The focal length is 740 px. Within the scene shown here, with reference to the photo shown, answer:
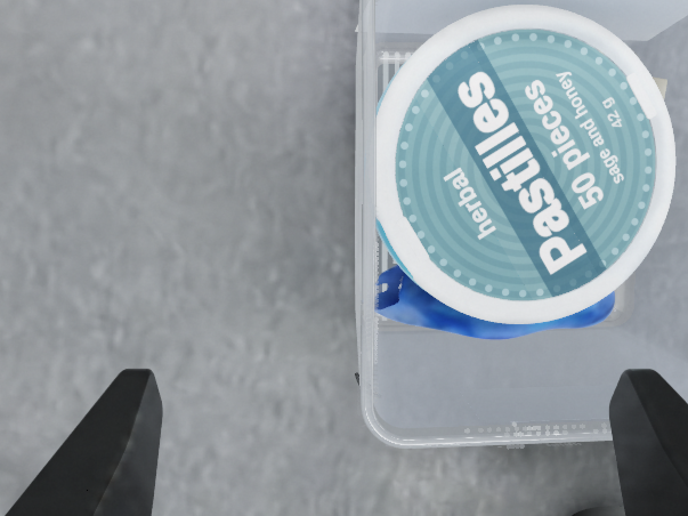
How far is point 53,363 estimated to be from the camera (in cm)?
21.1

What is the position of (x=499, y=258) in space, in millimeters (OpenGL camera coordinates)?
(37, 0, -178)

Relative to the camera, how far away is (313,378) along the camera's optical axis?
21.9 cm

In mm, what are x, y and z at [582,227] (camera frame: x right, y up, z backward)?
(58, 7, -180)

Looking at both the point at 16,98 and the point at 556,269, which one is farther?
the point at 16,98

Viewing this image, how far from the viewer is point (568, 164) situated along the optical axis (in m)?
0.178

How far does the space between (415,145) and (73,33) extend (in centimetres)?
10.2

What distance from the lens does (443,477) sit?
226mm

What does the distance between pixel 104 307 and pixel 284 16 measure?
9.7 centimetres

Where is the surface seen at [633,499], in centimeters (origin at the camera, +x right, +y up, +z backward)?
(3.9, -3.3, -10.0)

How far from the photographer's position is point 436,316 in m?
0.199

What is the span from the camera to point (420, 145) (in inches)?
6.83

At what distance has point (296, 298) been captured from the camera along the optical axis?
0.701 feet

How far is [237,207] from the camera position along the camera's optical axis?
212 mm

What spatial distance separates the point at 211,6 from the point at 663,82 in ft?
0.407

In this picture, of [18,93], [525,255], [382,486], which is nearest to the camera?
[525,255]

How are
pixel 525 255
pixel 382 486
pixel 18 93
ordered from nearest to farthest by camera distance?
pixel 525 255 < pixel 18 93 < pixel 382 486

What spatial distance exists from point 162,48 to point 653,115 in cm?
13.0

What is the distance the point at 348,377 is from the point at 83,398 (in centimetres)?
7.6

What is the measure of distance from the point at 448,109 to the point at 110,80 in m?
0.096

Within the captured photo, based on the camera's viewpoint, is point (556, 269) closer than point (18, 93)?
Yes

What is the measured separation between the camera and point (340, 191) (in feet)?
0.709

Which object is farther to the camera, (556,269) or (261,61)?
(261,61)
